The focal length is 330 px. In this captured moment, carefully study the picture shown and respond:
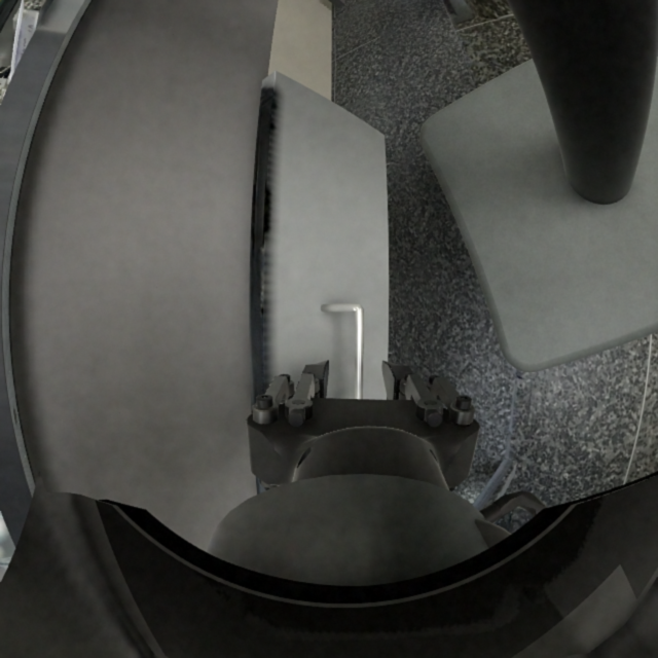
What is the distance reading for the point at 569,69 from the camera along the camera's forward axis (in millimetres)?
155

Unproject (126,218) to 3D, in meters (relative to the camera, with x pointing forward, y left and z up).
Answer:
(0.161, 0.117, 0.064)

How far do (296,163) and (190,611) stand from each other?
26.0 centimetres

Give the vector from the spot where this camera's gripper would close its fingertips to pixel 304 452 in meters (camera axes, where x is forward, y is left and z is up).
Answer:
(-0.138, 0.027, -0.013)

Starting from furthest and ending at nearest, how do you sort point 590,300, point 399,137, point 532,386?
point 399,137 → point 532,386 → point 590,300

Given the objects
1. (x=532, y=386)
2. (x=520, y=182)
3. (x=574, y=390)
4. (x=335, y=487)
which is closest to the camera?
(x=335, y=487)

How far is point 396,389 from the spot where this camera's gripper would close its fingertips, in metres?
0.06

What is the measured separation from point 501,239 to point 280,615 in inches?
24.49

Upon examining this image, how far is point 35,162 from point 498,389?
3.004ft

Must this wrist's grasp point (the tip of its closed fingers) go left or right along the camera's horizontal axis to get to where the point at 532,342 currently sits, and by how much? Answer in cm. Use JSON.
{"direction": "right", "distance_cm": 32.7}

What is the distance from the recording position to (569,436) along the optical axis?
633 millimetres

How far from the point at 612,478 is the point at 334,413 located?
864mm

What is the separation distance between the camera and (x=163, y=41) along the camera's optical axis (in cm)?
15.3

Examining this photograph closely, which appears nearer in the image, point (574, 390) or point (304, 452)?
point (304, 452)

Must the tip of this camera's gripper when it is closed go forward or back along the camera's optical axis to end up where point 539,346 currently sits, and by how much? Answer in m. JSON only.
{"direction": "forward", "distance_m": 0.248}

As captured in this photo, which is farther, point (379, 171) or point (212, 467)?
point (379, 171)

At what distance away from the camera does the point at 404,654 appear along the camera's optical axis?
0.041 feet

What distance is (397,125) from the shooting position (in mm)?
924

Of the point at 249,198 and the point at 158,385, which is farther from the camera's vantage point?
the point at 249,198

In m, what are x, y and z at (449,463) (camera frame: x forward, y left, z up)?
(0.106, -0.043, -0.048)

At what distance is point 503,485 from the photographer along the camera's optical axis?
2.024 ft

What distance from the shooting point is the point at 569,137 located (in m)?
0.27

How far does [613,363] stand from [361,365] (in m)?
0.71

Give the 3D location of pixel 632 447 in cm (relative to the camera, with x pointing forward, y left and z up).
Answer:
(51.3, -71.3, -27.9)

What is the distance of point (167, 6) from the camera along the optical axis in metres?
0.14

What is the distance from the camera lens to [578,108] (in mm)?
198

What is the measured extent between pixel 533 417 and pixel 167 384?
0.82m
